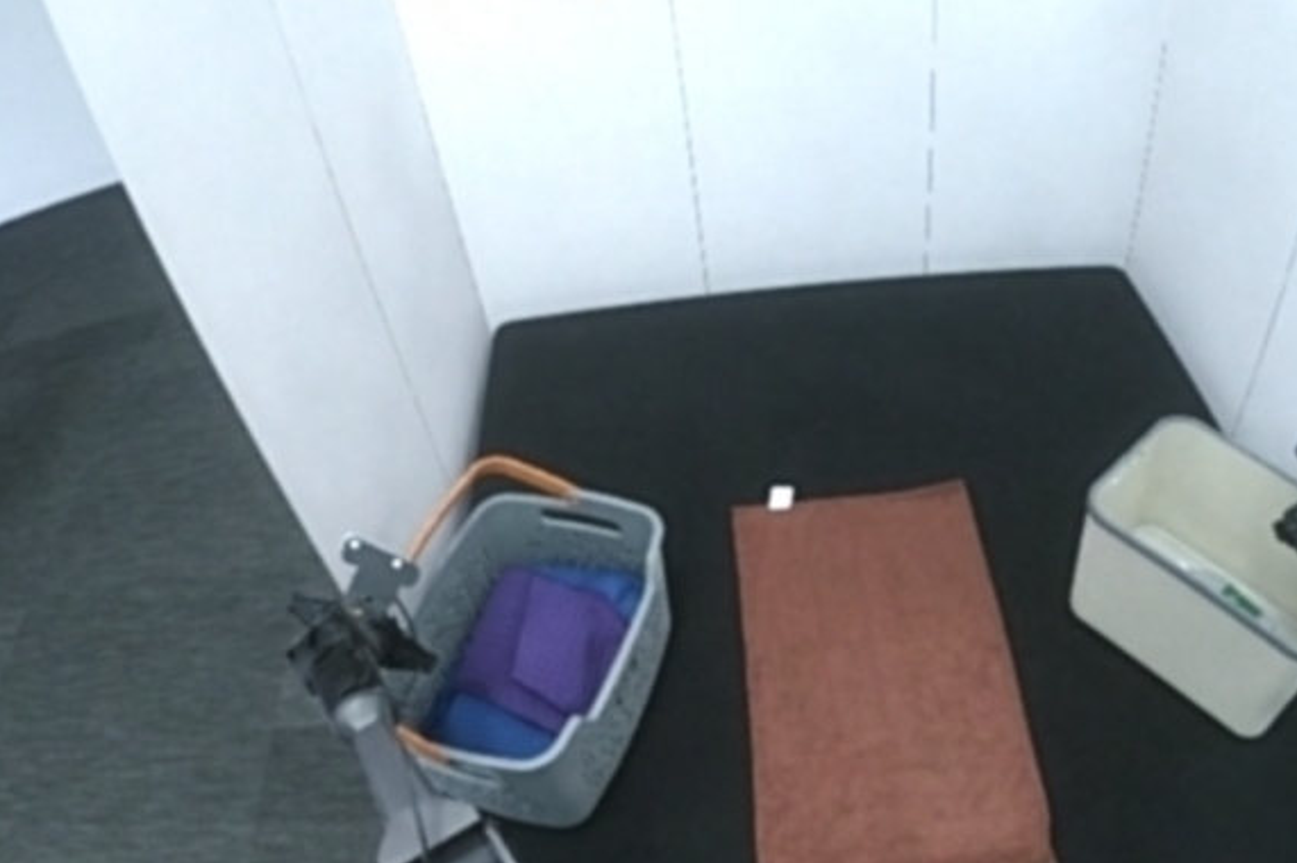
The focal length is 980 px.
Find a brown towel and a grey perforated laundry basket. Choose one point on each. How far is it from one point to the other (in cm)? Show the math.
Brown towel: at (902, 784), depth ≈ 111.2 cm
Grey perforated laundry basket: at (537, 789), depth ≈ 102.2 cm
Difference across the image ≈ 41.2 cm
Depth difference = 111.2 - 102.2 = 9.0 cm
Distance = sqrt(difference across the image^2 + depth difference^2) = sqrt(41.2^2 + 9.0^2) = 42.2 cm
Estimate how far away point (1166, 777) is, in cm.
107.0
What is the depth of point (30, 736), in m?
2.207
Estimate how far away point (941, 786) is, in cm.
110.3
